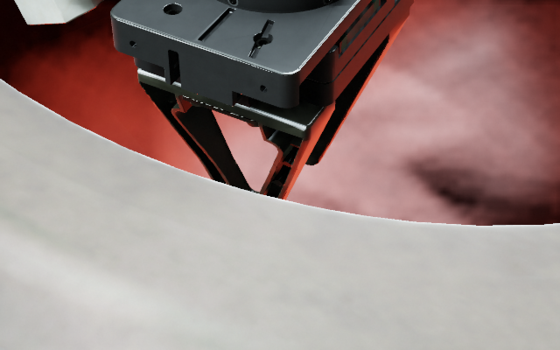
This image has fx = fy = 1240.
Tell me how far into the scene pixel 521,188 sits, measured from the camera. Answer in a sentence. Looking through the camera, pixel 521,188 is about 60.3 cm away.
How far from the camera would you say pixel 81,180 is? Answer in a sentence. Pixel 81,180 appears at a camera distance of 31.6 cm.
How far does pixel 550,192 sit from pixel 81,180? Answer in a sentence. The direct distance between pixel 81,180 and pixel 550,192 works out to 34.1 cm.
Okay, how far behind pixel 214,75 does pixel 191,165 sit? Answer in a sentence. Compared with pixel 214,75, pixel 191,165 is farther from the lens by 22.6 cm.
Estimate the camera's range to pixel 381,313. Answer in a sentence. The image puts pixel 381,313 at a depth of 29.6 cm.
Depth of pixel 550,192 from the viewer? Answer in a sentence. The camera sees pixel 550,192 at a depth of 60.4 cm.
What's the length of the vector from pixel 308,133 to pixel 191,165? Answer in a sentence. Pixel 308,133 and pixel 191,165 are 21.8 cm apart.
